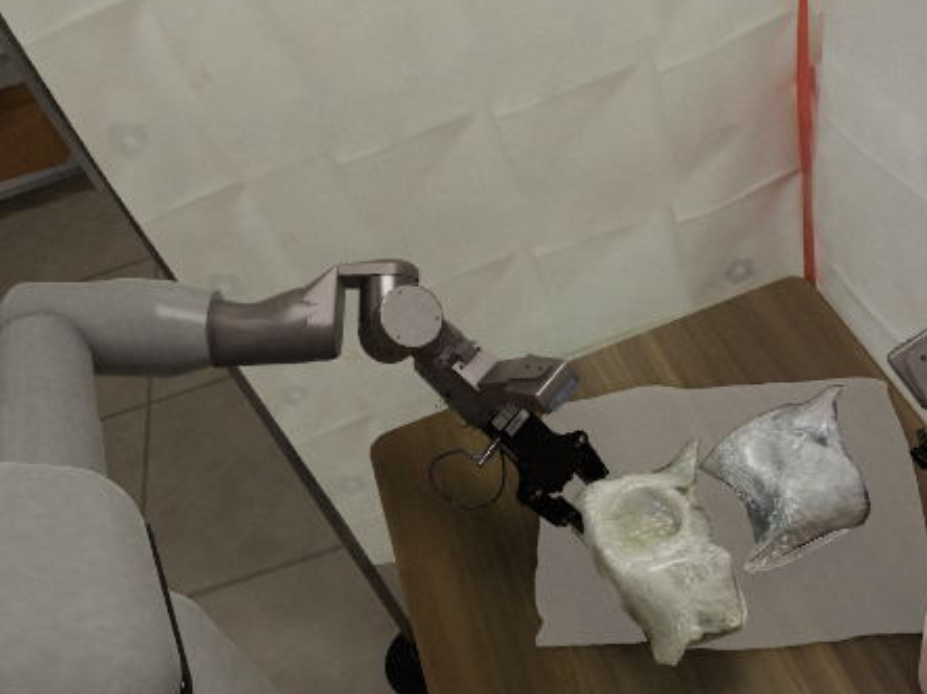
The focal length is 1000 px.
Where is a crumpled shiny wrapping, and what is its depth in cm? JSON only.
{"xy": [647, 517], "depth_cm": 95.2}
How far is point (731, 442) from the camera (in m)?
1.006
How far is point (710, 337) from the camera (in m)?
1.249
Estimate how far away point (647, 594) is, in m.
0.876
